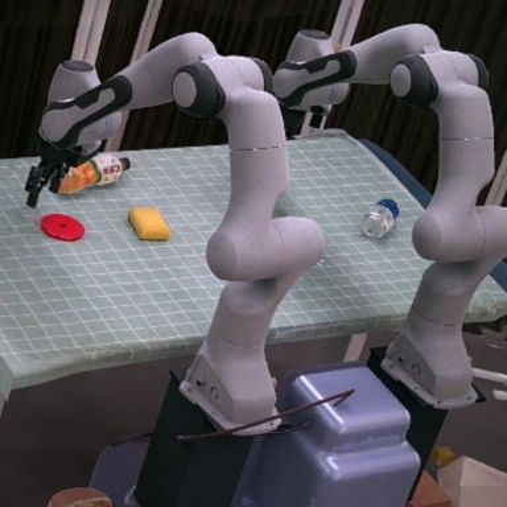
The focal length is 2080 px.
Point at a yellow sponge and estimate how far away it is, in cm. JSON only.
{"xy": [144, 226], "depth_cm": 453.2}
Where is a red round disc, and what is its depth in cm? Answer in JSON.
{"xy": [66, 227], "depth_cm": 448.0}
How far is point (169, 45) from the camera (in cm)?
405.1
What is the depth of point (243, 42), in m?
5.264
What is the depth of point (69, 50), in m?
4.852
